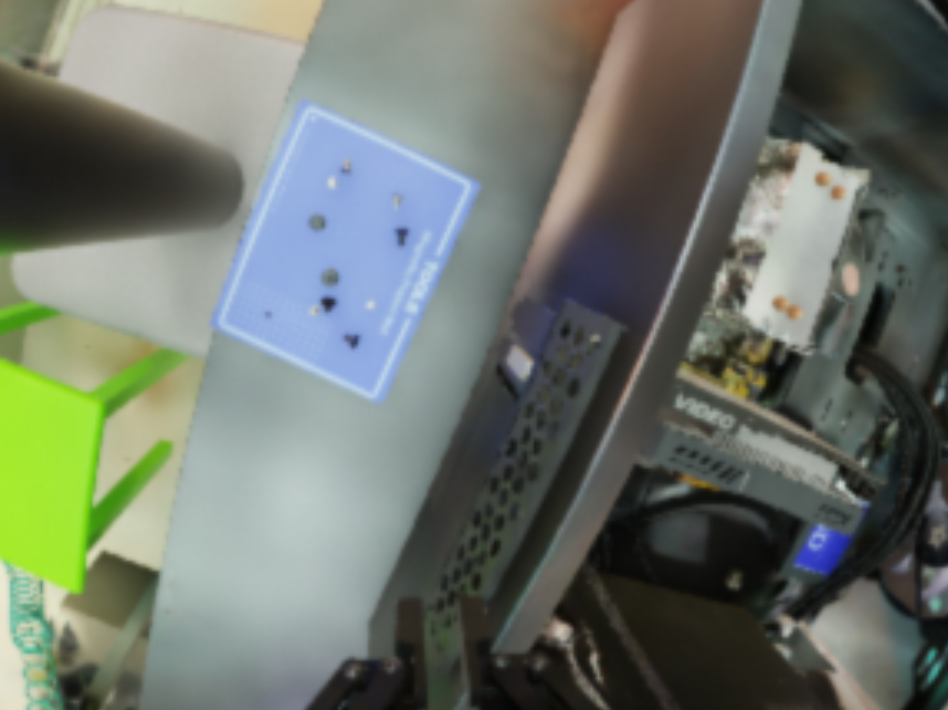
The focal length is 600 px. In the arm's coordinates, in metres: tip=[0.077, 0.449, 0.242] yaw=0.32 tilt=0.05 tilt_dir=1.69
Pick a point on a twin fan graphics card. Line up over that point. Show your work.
Twin fan graphics card: pixel (793, 469)
Where the gripper would land: (414, 414)
Error right in the picture ≈ 0.171 m
Error up in the picture ≈ 0.014 m (as if seen from straight overhead; perspective puts the point's pixel below the landing spot)
Picture right, in the arm's axes = (cos(yaw), sin(yaw)) = (cos(0.32), sin(0.32)) = (0.949, 0.315)
Picture up, in the arm's axes = (-sin(yaw), cos(yaw)) = (-0.315, 0.949)
Move = error right · picture right + error up · picture up = 0.171 · (0.949, 0.315) + 0.014 · (-0.315, 0.949) = (0.158, 0.067) m
New position = tip + move = (0.077, 0.449) + (0.158, 0.067) = (0.235, 0.516) m
Distance to move = √(0.158² + 0.067²) = 0.172 m
Lined up already (within 0.02 m)? 0.172 ≥ 0.02, so no
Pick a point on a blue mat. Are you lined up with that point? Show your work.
Blue mat: pixel (286, 263)
Where the gripper would land: (414, 414)
Error right in the picture ≈ -0.074 m
Error up in the picture ≈ 0.090 m
Picture right, in the arm's axes = (cos(yaw), sin(yaw)) = (cos(0.32), sin(0.32)) = (0.949, 0.315)
Picture up, in the arm's axes = (-sin(yaw), cos(yaw)) = (-0.315, 0.949)
Move = error right · picture right + error up · picture up = -0.074 · (0.949, 0.315) + 0.090 · (-0.315, 0.949) = (-0.099, 0.062) m
New position = tip + move = (0.077, 0.449) + (-0.099, 0.062) = (-0.022, 0.511) m
Distance to move = √((-0.099)² + 0.062²) = 0.117 m
Lined up (within 0.02 m)? 0.117 ≥ 0.02, so no
